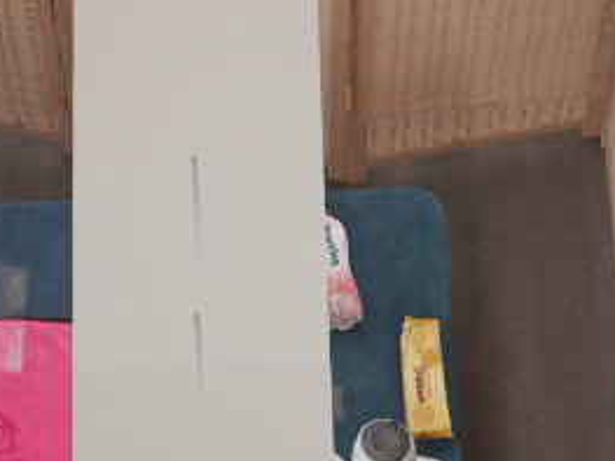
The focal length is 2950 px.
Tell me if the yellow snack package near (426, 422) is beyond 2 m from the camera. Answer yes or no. Yes.
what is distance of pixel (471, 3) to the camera Approx. 4.89 m.
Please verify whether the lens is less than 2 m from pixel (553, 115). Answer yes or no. No.
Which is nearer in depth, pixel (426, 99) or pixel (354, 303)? Pixel (354, 303).
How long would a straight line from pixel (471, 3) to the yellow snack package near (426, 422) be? Approx. 0.81 m.
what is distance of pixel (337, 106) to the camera Approx. 5.15 m.
